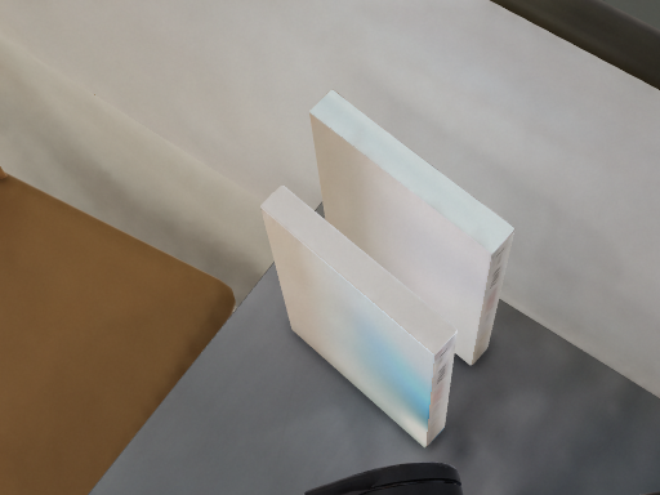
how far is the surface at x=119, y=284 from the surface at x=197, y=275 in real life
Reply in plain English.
I get 8.8 cm.
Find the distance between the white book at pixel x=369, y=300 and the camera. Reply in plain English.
Estimated at 69.1 cm.
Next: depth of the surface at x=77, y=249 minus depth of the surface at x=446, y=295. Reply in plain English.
Around 45.2 cm, I think.
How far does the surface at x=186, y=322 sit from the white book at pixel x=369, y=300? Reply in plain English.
~57.1 cm
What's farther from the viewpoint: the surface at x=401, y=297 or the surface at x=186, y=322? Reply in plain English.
The surface at x=186, y=322 is deeper.
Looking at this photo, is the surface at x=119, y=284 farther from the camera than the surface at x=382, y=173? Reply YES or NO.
YES.
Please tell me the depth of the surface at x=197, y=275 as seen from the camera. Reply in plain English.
I'd estimate 125.7 cm.
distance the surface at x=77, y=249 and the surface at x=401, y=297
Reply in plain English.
It comes to 67.2 cm.
